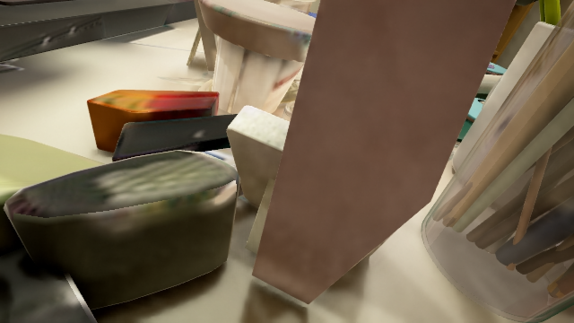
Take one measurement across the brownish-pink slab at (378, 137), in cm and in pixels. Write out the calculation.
Real span ≈ 2.5 cm
Edges: (295, 102), (445, 166)
Span in the image = √((445 − 295)² + (166 − 102)²) = 163 px
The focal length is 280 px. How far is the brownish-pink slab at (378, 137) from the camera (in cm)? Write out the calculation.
Depth = focal length × real span ÷ span in the image = 280 × 2.5 ÷ 163 = 4.3 cm
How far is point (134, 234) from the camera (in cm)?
7.4
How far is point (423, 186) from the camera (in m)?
0.05
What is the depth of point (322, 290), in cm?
9.1
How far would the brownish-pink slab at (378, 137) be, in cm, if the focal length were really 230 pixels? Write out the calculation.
Depth = focal length × real span ÷ span in the image = 230 × 2.5 ÷ 163 = 3.5 cm
